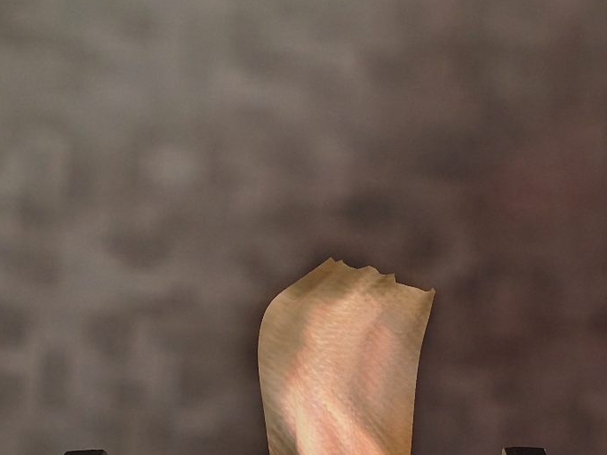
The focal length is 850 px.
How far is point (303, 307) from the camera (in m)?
0.193
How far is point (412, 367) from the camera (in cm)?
19.8
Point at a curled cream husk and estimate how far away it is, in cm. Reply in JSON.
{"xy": [320, 414], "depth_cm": 19.0}
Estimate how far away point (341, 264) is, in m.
0.193
